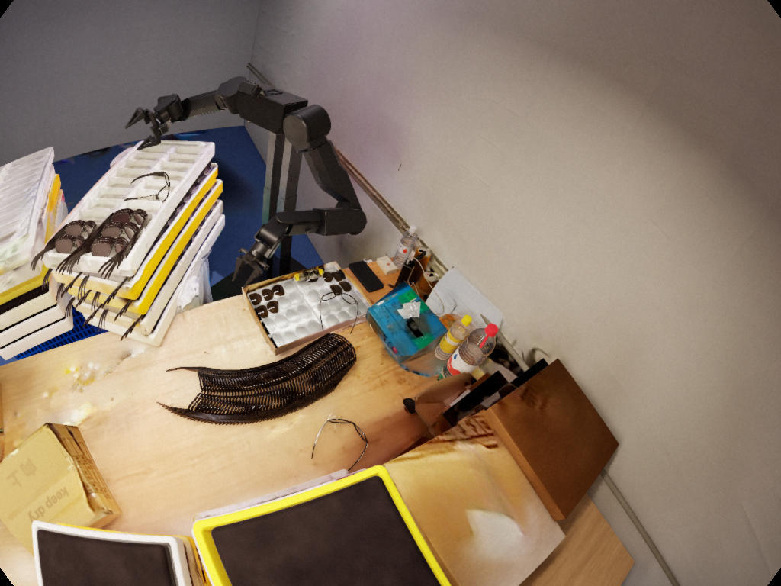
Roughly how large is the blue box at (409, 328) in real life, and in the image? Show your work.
Real span ≈ 25.5 cm
Opposite edges: (383, 296), (427, 351)
Apparent span = √((427 − 383)² + (351 − 296)²) = 70 px
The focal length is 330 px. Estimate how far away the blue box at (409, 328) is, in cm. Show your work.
Distance = focal length × real span ÷ apparent span = 330 × 25.5 ÷ 70 = 120.2 cm
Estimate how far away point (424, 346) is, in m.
1.121
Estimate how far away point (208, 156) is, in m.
1.057
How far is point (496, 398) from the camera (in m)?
0.851
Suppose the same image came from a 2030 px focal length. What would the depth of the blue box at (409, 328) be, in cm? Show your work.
Distance = focal length × real span ÷ apparent span = 2030 × 25.5 ÷ 70 = 739.5 cm
